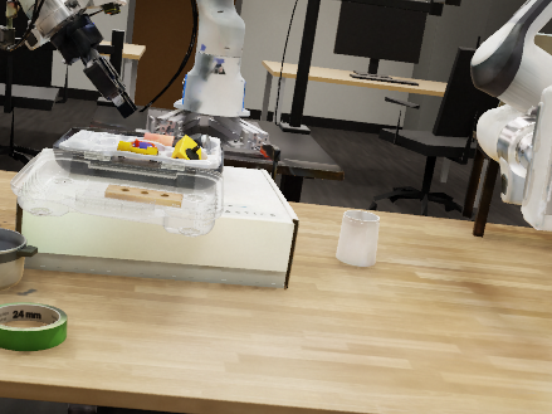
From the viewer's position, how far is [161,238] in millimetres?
1177

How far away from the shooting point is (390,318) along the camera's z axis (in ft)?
3.874

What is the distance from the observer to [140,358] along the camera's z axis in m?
0.940

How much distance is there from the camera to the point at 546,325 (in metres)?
1.252

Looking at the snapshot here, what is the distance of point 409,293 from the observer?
129.9 centimetres

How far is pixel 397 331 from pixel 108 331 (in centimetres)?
41.2

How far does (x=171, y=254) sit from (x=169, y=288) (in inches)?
2.11

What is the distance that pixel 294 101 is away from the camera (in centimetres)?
224.0

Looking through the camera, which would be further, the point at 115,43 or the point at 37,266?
the point at 115,43

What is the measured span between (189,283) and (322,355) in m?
0.269

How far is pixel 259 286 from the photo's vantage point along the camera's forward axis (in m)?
1.229

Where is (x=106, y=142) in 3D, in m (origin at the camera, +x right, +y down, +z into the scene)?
(-0.303, -0.114, 1.386)

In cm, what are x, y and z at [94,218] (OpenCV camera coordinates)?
(-26.8, 1.7, 115.1)

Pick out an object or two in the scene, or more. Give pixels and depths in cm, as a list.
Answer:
- pot [3, 256]: 104.0 cm
- white mug [358, 253]: 138.7 cm
- green tape roll [18, 339]: 90.3 cm
- clear plastic container [38, 183]: 116.8 cm
- yellow toy [181, 147]: 131.0 cm

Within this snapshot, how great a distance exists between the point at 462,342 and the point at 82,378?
21.47 inches

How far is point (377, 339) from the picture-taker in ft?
3.615

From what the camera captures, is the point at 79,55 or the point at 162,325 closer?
the point at 162,325
